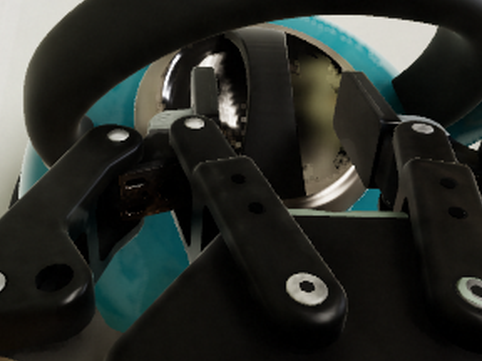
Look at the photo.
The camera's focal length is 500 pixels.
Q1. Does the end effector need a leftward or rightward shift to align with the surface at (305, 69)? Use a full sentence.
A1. The side of the gripper that the surface at (305, 69) is on is the right.

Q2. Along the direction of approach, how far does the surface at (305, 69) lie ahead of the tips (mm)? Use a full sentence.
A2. Depth-wise, along the approach, the surface at (305, 69) lies in front of the fingers by 38mm.

